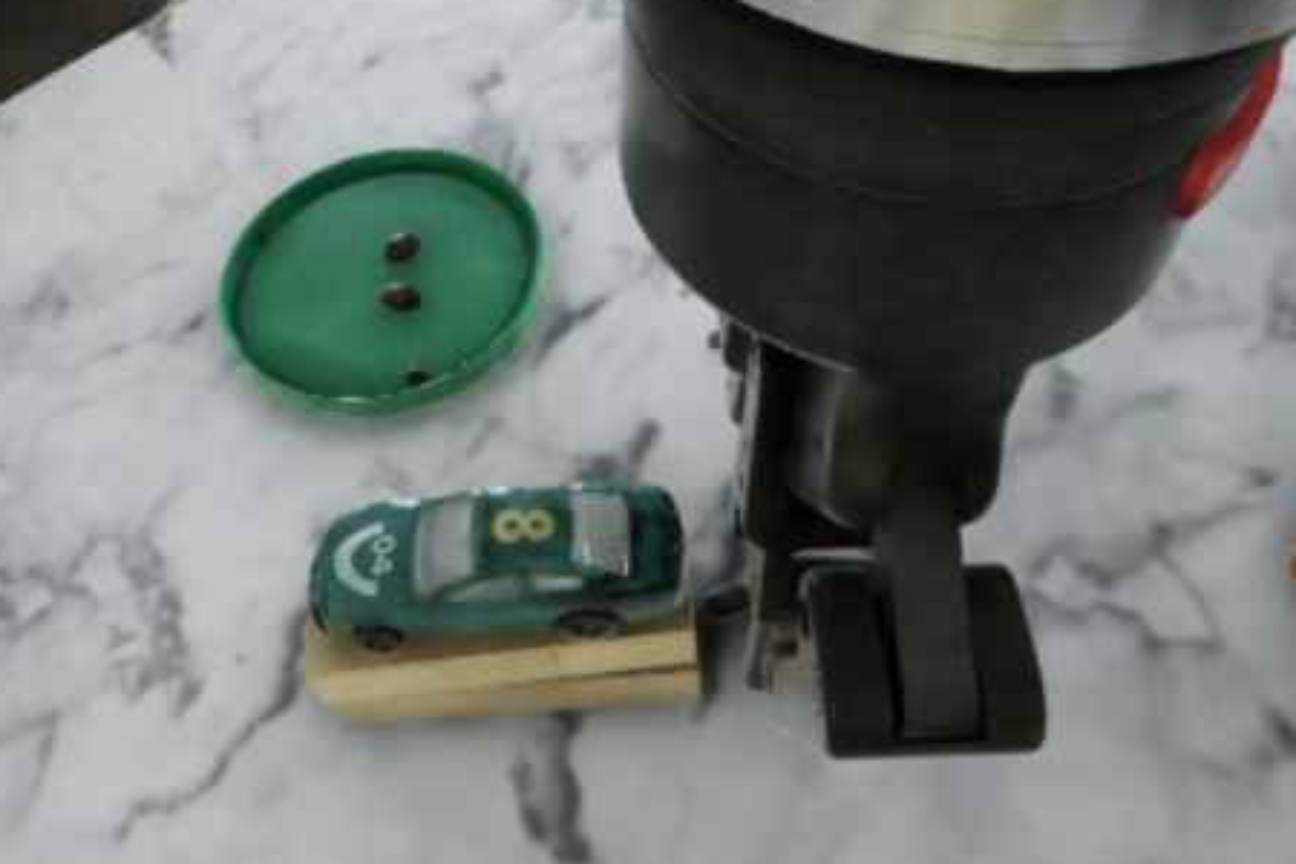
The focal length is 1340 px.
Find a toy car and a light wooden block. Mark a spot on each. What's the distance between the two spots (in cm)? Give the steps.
Toy car: pixel (568, 565), depth: about 24.1 cm
Light wooden block: pixel (424, 660), depth: about 25.3 cm
Gap in the image plane: about 3.4 cm
Depth gap = 25.3 - 24.1 = 1.2 cm
Straight-line distance = sqrt(gap in the image plane^2 + depth gap^2) = sqrt(3.4^2 + 1.2^2) = 3.6 cm
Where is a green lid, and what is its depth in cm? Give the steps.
Pixel: (338, 318)
Edges: (236, 357), (532, 209)
Apparent size = sqrt((532 - 236)^2 + (357 - 209)^2) = 331 px
True size: about 8.7 cm
Distance from the camera = focal length * true size / apparent size = 1340 * 8.7 / 331 = 35.2 cm
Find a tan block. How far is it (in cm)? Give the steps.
Pixel: (640, 689)
Edges: (342, 722), (699, 679)
Apparent size = sqrt((699 - 342)^2 + (722 - 679)^2) = 360 px
True size: about 7.5 cm
Distance from the camera = focal length * true size / apparent size = 1340 * 7.5 / 360 = 27.9 cm
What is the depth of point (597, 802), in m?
0.261
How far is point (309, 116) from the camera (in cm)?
40.1
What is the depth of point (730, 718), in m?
0.268
